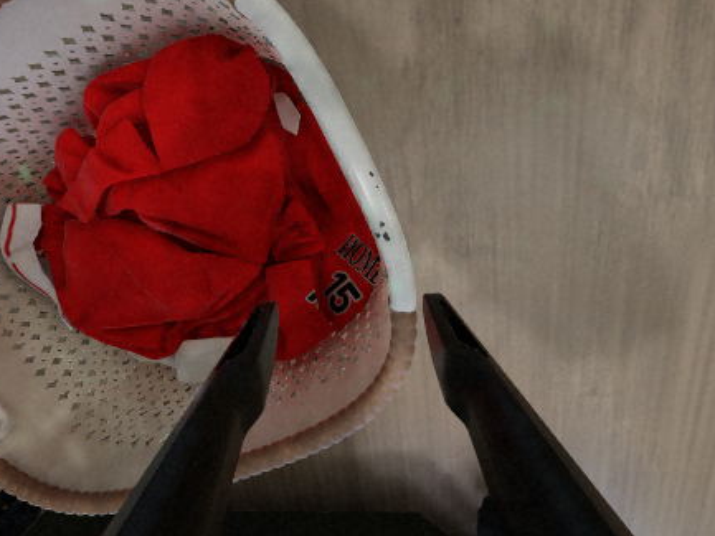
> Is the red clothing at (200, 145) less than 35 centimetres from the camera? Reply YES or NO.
YES
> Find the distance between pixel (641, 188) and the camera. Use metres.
0.264 metres from the camera.
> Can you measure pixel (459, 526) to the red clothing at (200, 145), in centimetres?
~43.2 centimetres
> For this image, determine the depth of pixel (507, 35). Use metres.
0.240 metres or so.
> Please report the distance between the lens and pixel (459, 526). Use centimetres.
Close to 38.7 centimetres.
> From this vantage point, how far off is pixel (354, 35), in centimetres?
It's about 24.6 centimetres away.
